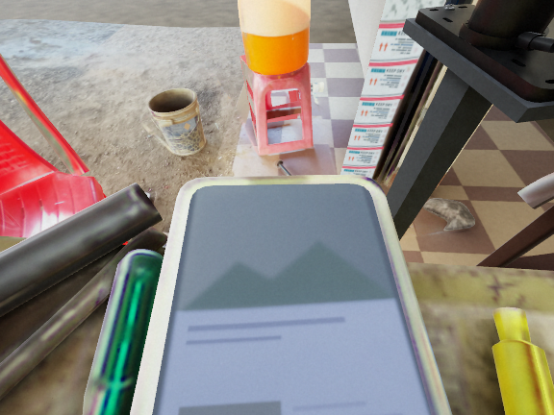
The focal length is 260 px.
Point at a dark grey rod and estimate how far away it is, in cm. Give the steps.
Location: (22, 262)
Opposite edges: (3, 250), (31, 297)
Apparent size = sqrt((31 - 3)**2 + (297 - 250)**2) = 55 px
Physical size ~ 2.3 cm
Distance from the camera = focal length * physical size / apparent size = 260 * 2.3 / 55 = 10.9 cm
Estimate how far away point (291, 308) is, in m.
0.076
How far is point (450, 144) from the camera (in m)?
0.321
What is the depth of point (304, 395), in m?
0.064
